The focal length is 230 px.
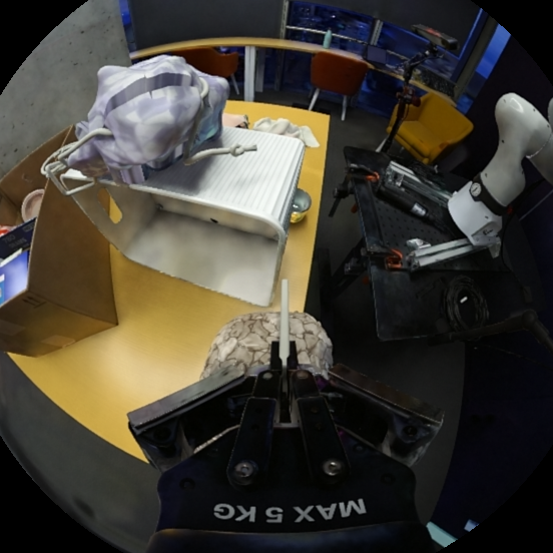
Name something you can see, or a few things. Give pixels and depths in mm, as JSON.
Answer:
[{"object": "white cord", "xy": [49, 172], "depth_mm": 150}]

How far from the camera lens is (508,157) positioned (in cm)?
25.0

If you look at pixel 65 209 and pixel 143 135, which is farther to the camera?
pixel 65 209

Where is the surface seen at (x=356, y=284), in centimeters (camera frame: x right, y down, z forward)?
(47.7, 4.8, 129.5)

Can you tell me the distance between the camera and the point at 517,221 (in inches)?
24.37

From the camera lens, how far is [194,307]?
1.484ft

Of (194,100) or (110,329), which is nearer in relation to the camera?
(194,100)

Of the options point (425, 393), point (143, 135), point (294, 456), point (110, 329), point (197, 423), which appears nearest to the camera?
point (294, 456)

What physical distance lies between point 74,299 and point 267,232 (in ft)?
1.381

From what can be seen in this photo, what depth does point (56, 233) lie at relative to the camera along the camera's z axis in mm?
260

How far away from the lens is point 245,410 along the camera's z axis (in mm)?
76

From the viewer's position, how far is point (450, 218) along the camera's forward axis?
1.772 ft

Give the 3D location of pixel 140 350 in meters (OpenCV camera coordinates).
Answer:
(-0.291, 0.161, 0.407)

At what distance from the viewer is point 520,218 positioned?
0.765 meters

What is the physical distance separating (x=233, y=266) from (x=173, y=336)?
0.198m

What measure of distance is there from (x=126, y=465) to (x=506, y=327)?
173.5 cm

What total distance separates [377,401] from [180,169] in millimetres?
273

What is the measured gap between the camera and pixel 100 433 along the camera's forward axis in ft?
1.047
